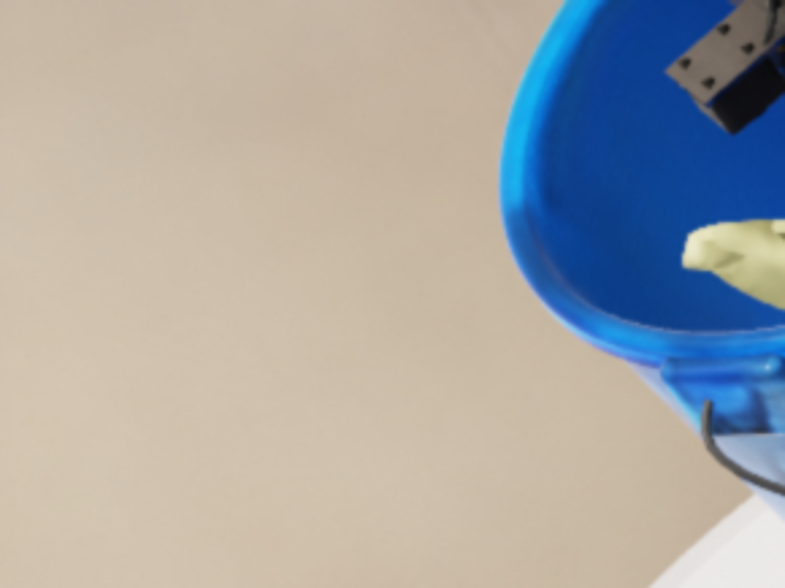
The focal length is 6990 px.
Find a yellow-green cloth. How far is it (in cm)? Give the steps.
Pixel: (748, 250)
Edges: (774, 220), (780, 308)
Size in pixels = √((780 - 774)² + (308 - 220)²) = 88 px
Physical size ≈ 2.8 cm
Distance from the camera = focal length × physical size / size in pixels = 6990 × 2.8 / 88 = 222.4 cm
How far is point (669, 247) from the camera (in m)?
2.245
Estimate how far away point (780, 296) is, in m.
2.173
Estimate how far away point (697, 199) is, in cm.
226.0
